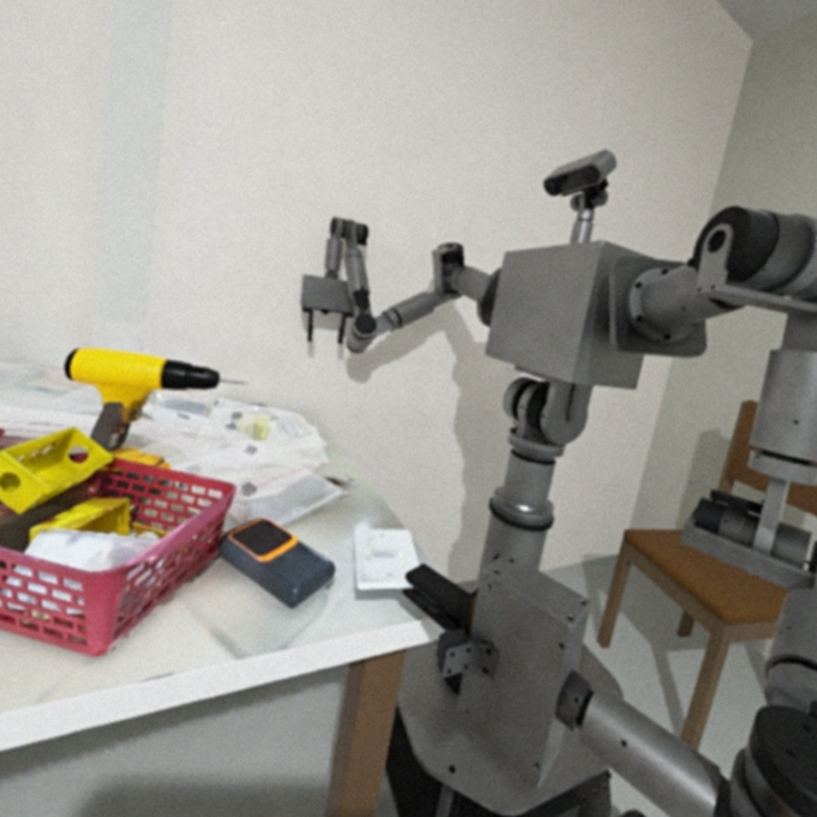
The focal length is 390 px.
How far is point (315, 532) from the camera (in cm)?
57.1
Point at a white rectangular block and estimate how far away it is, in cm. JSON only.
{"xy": [373, 552], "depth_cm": 45.9}
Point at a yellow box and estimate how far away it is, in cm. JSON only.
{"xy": [37, 470], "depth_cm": 45.1}
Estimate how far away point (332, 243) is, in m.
1.01
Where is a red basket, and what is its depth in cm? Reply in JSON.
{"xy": [93, 625], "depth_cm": 32.7}
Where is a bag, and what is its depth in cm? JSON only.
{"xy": [287, 422], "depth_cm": 88.9}
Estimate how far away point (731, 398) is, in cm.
174.2
